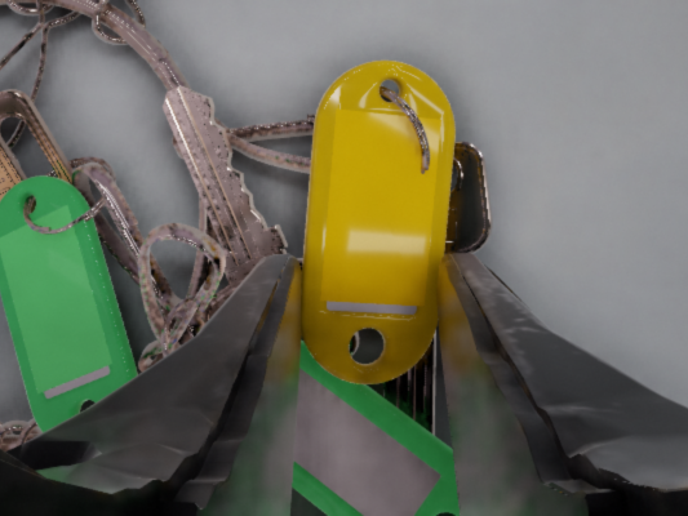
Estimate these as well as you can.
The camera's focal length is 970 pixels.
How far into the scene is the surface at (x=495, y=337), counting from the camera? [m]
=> Approximately 0.104 m.
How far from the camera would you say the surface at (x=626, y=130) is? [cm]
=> Maybe 14.4 cm.
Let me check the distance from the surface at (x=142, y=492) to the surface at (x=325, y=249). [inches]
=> The distance is about 3.4 in.
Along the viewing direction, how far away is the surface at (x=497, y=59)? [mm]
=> Around 150 mm.
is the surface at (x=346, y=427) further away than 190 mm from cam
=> No.
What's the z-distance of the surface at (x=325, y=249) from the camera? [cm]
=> Looks like 14.3 cm.
